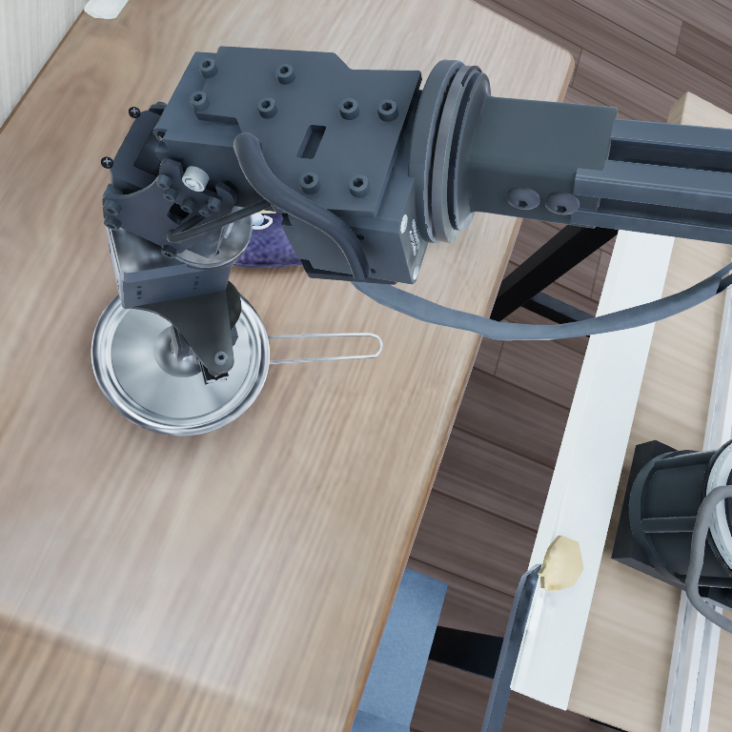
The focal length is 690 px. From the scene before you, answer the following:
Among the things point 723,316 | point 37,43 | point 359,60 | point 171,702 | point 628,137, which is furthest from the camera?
point 723,316

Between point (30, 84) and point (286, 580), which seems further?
point (30, 84)

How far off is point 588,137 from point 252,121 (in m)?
0.089

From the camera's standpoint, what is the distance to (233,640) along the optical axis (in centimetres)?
40.0

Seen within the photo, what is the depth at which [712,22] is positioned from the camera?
5.667 ft

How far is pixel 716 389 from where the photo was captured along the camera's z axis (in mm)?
554

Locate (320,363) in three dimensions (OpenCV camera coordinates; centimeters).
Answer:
(-3.0, -0.2, 46.2)

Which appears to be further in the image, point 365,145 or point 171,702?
point 171,702

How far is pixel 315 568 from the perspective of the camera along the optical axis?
0.424 metres

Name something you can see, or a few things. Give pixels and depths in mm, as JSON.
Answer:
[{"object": "silver pot", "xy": [245, 403], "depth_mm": 409}]

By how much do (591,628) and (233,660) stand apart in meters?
0.243

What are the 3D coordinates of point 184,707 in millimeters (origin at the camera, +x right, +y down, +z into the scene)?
(-100, 189, 384)

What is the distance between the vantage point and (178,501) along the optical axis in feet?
1.355

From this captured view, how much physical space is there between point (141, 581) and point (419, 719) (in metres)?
0.823

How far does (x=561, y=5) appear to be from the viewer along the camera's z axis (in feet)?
5.236

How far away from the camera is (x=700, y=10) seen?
1727 mm

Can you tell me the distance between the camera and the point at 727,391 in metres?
0.540
